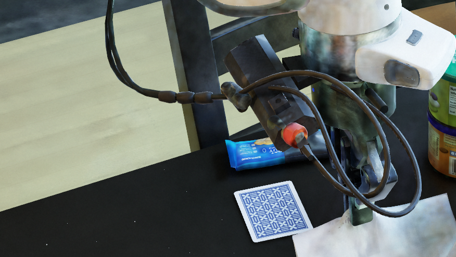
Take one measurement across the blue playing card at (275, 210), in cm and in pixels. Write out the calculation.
Actual size ≈ 6.3 cm
Edge pixels: (243, 217), (302, 205)
Size in pixels = √((302 − 243)² + (217 − 205)²) = 60 px
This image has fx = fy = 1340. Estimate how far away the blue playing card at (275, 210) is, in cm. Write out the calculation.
Depth = focal length × actual size ÷ size in pixels = 1340 × 6.3 ÷ 60 = 140.7 cm
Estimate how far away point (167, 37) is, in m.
3.097
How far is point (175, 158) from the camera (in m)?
1.463
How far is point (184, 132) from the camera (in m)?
2.800
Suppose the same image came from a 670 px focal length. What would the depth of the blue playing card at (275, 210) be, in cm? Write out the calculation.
Depth = focal length × actual size ÷ size in pixels = 670 × 6.3 ÷ 60 = 70.3 cm
